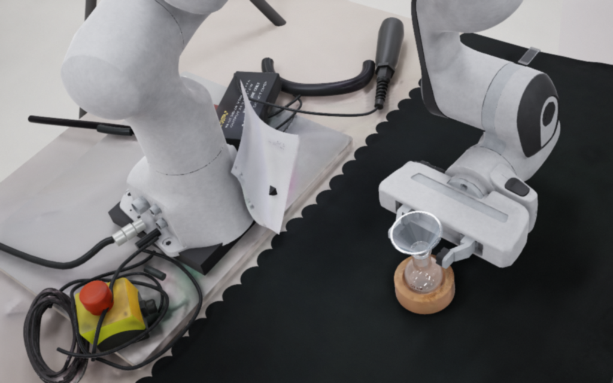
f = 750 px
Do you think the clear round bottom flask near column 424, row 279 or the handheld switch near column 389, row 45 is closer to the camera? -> clear round bottom flask
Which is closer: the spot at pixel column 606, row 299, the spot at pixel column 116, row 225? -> spot at pixel column 606, row 299
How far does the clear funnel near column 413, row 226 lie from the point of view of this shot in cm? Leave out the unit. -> 95
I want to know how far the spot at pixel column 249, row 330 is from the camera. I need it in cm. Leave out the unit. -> 102
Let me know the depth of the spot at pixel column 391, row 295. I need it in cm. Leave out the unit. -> 103
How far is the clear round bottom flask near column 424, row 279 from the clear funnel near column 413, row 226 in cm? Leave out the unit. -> 7
